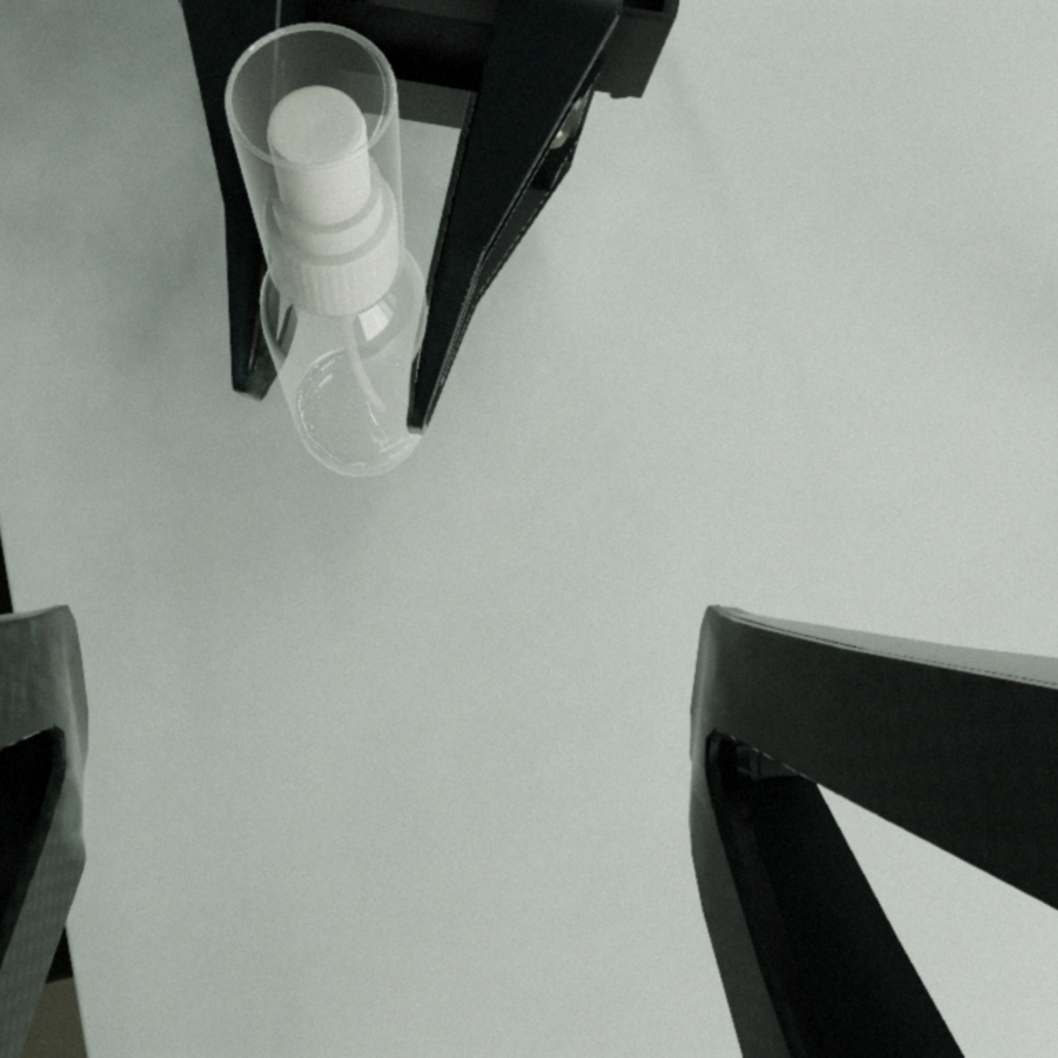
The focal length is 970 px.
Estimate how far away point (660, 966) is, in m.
0.231
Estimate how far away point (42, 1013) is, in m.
0.906
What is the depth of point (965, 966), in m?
0.230
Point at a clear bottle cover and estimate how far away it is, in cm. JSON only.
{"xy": [309, 225], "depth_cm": 13.9}
